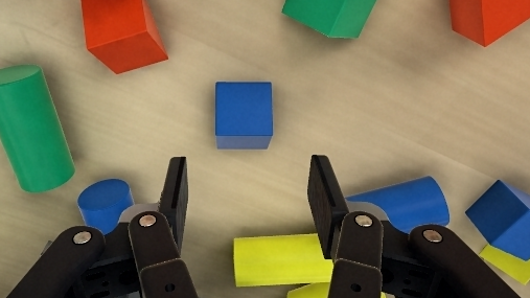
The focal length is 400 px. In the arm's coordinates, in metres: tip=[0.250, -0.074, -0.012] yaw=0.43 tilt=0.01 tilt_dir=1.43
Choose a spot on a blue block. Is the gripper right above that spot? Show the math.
Blue block: at (254, 113)
Going straight down, the gripper lands at: (244, 128)
Error right in the picture ≈ 0.006 m
Error up in the picture ≈ 0.006 m
Picture right, in the arm's axes = (cos(yaw), sin(yaw)) = (cos(0.43), sin(0.43)) = (0.909, 0.417)
Picture up, in the arm's axes = (-sin(yaw), cos(yaw)) = (-0.417, 0.909)
Move = error right × picture right + error up × picture up = 0.006 × (0.909, 0.417) + 0.006 × (-0.417, 0.909) = (0.003, 0.008) m
New position = tip + move = (0.250, -0.074) + (0.003, 0.008) = (0.253, -0.066) m
Length of the move = √(0.003² + 0.008²) = 0.009 m
Lined up (within 0.02 m)? 0.009 < 0.02, so yes
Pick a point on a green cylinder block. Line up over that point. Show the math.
Green cylinder block: at (32, 162)
Going straight down, the gripper lands at: (244, 128)
Error right in the picture ≈ -0.106 m
Error up in the picture ≈ -0.014 m
Picture right, in the arm's axes = (cos(yaw), sin(yaw)) = (cos(0.43), sin(0.43)) = (0.909, 0.417)
Picture up, in the arm's axes = (-sin(yaw), cos(yaw)) = (-0.417, 0.909)
Move = error right × picture right + error up × picture up = -0.106 × (0.909, 0.417) + (-0.014) × (-0.417, 0.909) = (-0.091, -0.057) m
New position = tip + move = (0.250, -0.074) + (-0.091, -0.057) = (0.159, -0.131) m
Length of the move = √((-0.091)² + (-0.057)²) = 0.107 m
Lined up already (within 0.02 m)? 0.107 ≥ 0.02, so no
